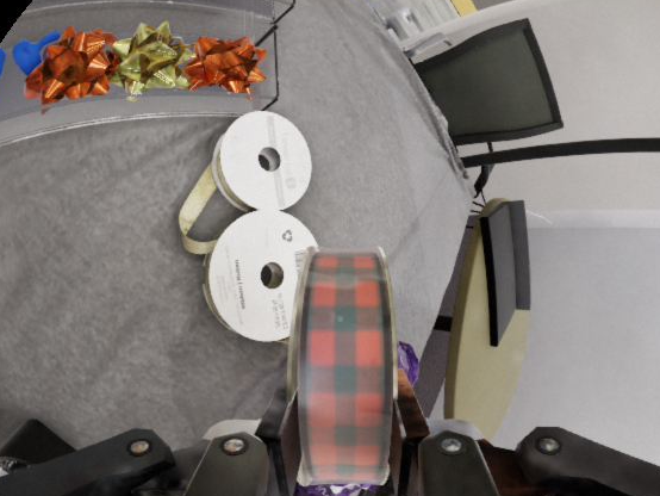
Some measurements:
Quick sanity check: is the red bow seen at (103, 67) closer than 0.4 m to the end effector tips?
Yes.

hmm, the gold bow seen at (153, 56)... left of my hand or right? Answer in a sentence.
That's left.

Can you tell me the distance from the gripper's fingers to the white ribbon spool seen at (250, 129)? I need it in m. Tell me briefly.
0.195 m.

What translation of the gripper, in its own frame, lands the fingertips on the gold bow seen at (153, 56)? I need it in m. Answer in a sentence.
You'd move 0.130 m to the left, 0.181 m up and 0.049 m forward.

